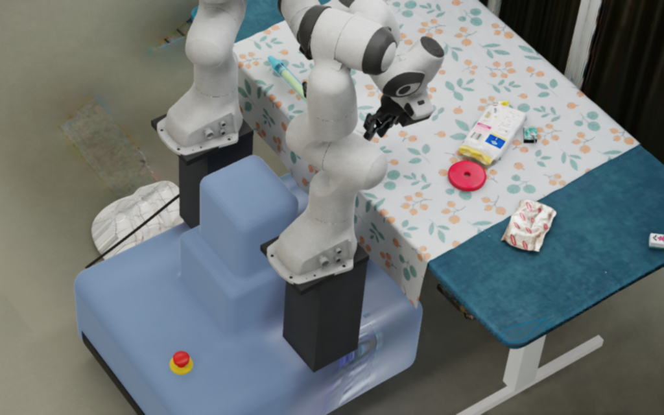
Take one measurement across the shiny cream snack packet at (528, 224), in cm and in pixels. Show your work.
Real size ~ 9.4 cm
Edges: (511, 217), (546, 232)
Size in pixels = sqrt((546 - 511)**2 + (232 - 217)**2) = 38 px
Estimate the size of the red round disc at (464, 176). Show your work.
Real size ~ 9.9 cm
Edges: (447, 176), (486, 176)
Size in pixels = 486 - 447 = 39 px
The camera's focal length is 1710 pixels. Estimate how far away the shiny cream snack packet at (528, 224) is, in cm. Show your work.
Depth = focal length * real size / size in pixels = 1710 * 9.4 / 38 = 423.0 cm
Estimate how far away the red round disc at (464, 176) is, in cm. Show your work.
Depth = focal length * real size / size in pixels = 1710 * 9.9 / 39 = 434.1 cm
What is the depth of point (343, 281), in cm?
417.6
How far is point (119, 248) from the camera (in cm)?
498.2
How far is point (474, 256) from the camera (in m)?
4.177
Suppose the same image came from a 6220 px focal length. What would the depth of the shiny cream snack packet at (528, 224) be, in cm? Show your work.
Depth = focal length * real size / size in pixels = 6220 * 9.4 / 38 = 1538.6 cm
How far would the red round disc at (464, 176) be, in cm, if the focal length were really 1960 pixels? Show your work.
Depth = focal length * real size / size in pixels = 1960 * 9.9 / 39 = 497.5 cm
